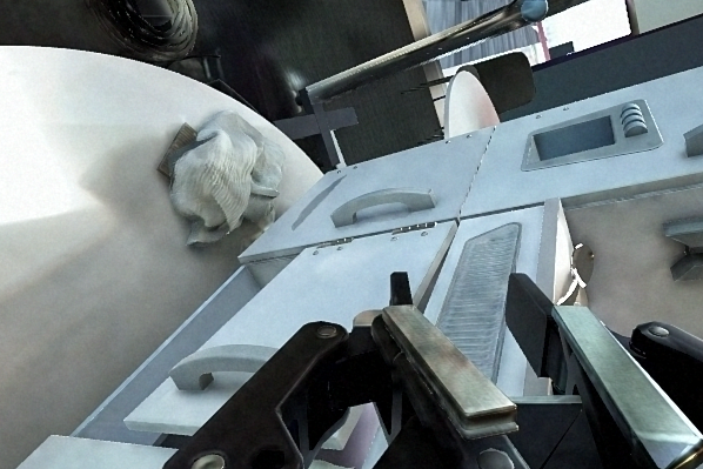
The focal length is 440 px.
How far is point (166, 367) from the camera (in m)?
0.435
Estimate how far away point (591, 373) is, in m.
0.088
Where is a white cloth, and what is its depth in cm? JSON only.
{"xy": [211, 196], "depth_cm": 55.6}
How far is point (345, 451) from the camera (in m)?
0.476
